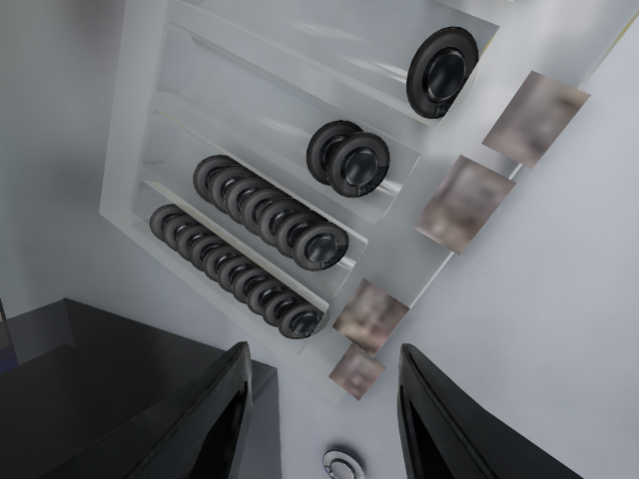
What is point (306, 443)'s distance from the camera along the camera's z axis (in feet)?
0.737

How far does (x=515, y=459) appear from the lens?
4.6 centimetres

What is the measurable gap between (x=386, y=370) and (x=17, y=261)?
446 millimetres

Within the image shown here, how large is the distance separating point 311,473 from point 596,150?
27.7cm

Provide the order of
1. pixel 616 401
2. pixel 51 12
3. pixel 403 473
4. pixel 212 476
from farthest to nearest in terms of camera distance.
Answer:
1. pixel 51 12
2. pixel 403 473
3. pixel 616 401
4. pixel 212 476

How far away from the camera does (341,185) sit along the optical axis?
13.9cm

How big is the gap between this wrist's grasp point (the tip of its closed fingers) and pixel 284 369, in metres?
0.136

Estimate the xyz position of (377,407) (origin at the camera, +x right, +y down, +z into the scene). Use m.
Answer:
(0.038, 0.110, 0.189)

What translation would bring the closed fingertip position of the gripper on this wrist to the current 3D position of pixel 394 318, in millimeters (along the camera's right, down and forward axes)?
(36, -1, 45)

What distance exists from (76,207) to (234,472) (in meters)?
0.299

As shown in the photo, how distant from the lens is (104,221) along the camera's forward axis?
260 millimetres

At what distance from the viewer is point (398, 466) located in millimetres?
194

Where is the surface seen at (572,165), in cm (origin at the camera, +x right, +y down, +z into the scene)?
(10.6, -3.1, 12.1)

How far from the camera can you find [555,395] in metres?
0.145

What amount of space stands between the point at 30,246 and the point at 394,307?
411 mm

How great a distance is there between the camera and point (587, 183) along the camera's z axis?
0.120 m

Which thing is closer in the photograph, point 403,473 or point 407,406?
point 407,406

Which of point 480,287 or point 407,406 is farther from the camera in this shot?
point 480,287

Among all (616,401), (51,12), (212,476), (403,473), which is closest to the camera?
(212,476)

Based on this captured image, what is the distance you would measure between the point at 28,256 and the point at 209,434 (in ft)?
1.316

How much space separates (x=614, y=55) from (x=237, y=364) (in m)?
0.172

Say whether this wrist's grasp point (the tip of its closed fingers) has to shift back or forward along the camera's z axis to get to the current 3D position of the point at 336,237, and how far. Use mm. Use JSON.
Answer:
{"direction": "forward", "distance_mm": 59}

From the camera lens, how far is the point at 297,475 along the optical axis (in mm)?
238

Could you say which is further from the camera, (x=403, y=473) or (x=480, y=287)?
(x=403, y=473)

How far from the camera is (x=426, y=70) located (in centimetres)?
11.1

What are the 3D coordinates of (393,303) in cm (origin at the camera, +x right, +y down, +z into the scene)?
(3.6, 3.1, 13.9)

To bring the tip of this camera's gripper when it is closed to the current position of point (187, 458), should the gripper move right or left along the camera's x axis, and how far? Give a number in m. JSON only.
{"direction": "left", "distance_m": 0.027}
